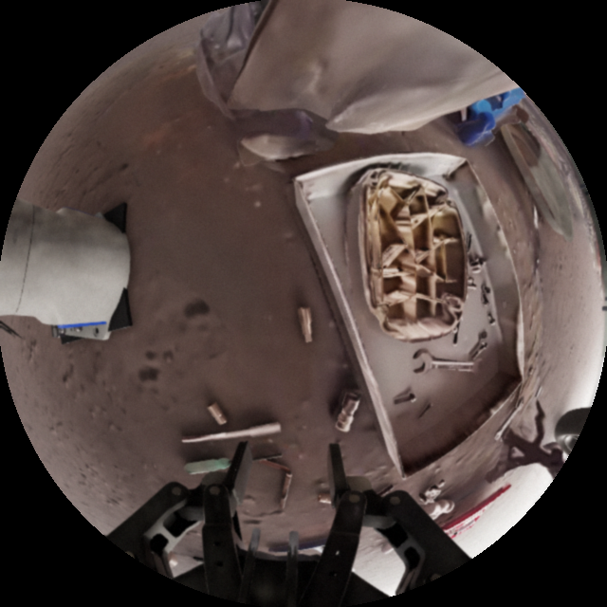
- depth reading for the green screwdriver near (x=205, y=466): 0.191 m.
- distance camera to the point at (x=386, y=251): 0.215 m.
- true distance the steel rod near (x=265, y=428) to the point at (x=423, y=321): 0.214 m.
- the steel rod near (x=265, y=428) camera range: 0.201 m.
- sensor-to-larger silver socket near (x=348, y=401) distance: 0.203 m.
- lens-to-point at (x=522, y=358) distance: 0.182 m.
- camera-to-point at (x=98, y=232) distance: 0.151 m.
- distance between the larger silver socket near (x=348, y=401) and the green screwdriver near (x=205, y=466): 0.201 m.
